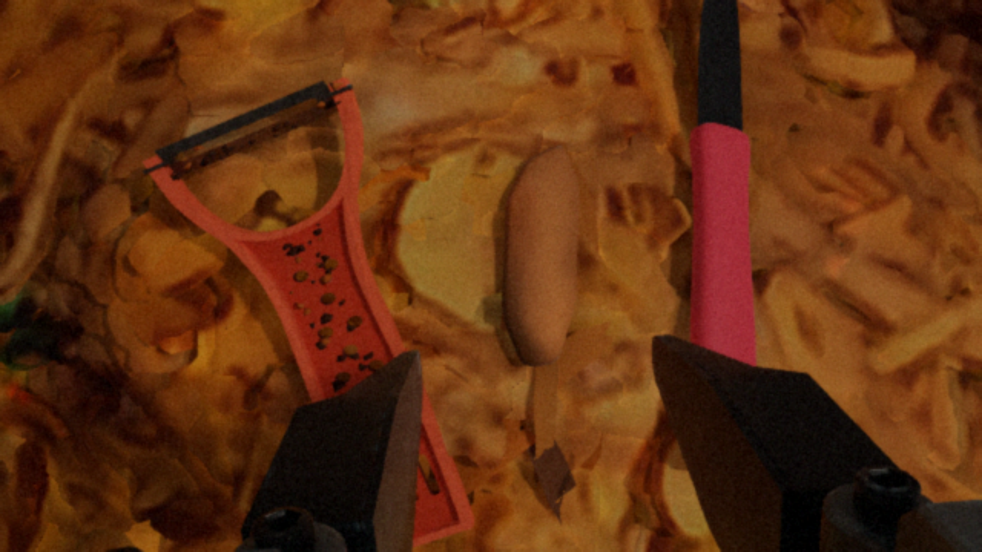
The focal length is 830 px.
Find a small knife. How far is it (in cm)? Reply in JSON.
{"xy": [728, 316], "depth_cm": 21.9}
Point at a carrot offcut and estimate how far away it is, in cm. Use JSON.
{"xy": [545, 201], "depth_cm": 21.0}
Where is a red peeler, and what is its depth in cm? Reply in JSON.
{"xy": [284, 253], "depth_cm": 20.1}
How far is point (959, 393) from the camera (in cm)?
26.3
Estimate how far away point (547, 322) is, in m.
0.21
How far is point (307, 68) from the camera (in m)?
0.20
